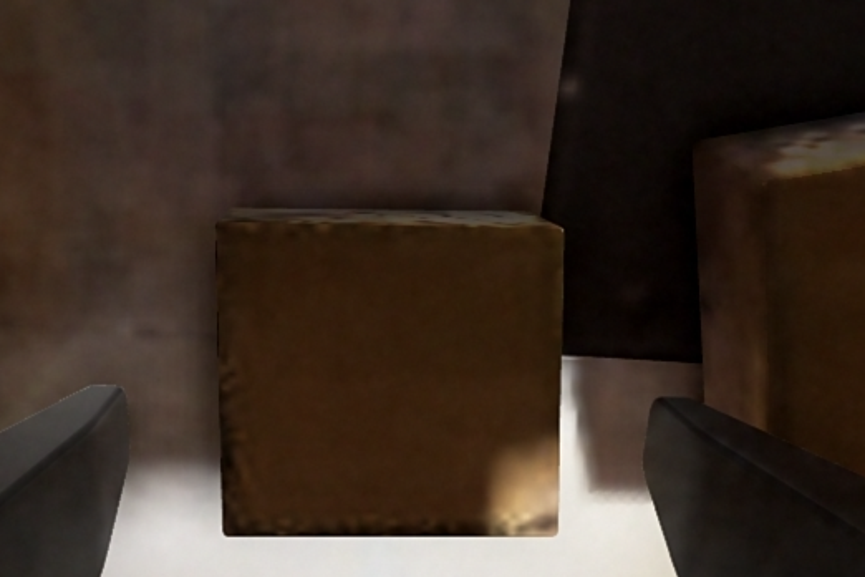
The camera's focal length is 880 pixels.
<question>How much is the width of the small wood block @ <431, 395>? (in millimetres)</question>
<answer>44 mm.</answer>
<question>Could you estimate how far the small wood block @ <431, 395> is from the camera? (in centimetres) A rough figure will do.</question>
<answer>12 cm.</answer>
